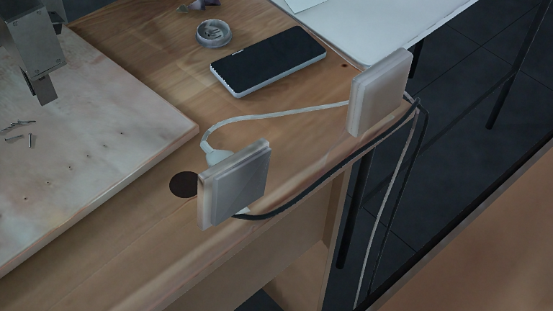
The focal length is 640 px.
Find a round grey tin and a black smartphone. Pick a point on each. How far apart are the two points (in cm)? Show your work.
Round grey tin: at (226, 36), depth ≈ 99.8 cm
Black smartphone: at (238, 67), depth ≈ 95.8 cm
Difference across the image ≈ 5.8 cm
Depth difference = 99.8 - 95.8 = 4.0 cm
Distance = sqrt(difference across the image^2 + depth difference^2) = sqrt(5.8^2 + 4.0^2) = 7.0 cm
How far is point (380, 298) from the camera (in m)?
1.481
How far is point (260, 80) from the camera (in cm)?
94.1
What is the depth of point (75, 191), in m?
0.800
